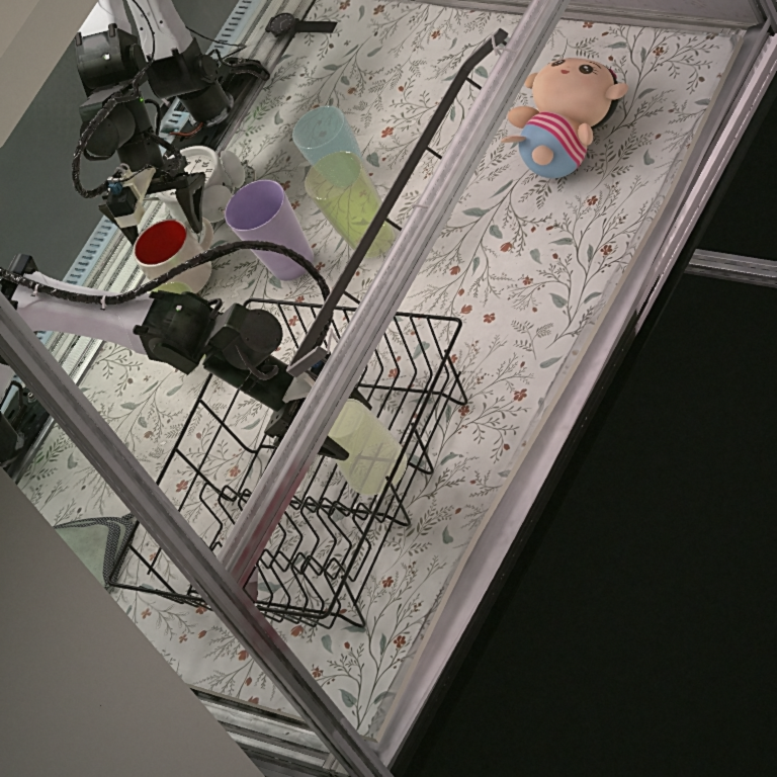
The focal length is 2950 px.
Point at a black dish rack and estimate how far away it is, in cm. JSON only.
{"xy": [447, 356], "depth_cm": 365.6}
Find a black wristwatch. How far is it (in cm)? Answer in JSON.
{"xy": [281, 20], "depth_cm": 434.0}
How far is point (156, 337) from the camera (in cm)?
355.9
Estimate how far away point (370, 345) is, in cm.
331.4
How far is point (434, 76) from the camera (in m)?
4.151
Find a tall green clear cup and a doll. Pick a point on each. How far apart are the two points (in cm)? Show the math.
Tall green clear cup: at (332, 178), depth ~ 395.1 cm
Doll: at (549, 153), depth ~ 387.5 cm
Gap in the image plane ~ 28.8 cm
Depth gap = 395.1 - 387.5 = 7.6 cm
Total distance = sqrt(gap in the image plane**2 + depth gap**2) = sqrt(28.8**2 + 7.6**2) = 29.8 cm
